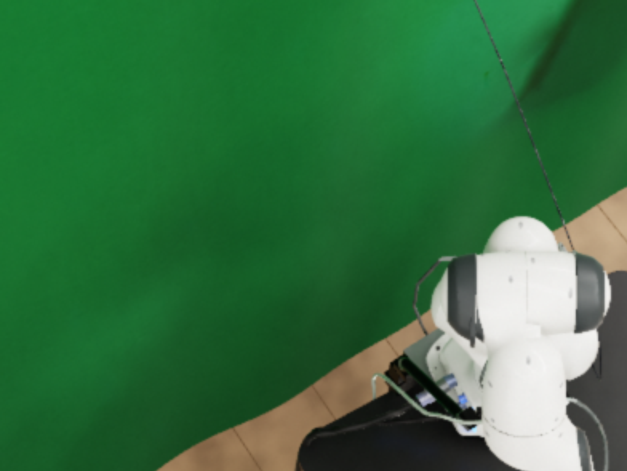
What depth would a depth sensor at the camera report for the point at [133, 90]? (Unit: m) 2.50 m
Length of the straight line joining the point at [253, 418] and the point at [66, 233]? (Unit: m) 1.13 m
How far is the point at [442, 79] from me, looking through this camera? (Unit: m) 3.05 m
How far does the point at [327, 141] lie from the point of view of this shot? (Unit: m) 2.97 m
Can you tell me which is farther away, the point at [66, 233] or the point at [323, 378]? The point at [323, 378]
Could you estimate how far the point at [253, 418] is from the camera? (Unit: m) 3.76 m
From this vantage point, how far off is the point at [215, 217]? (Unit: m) 2.95 m
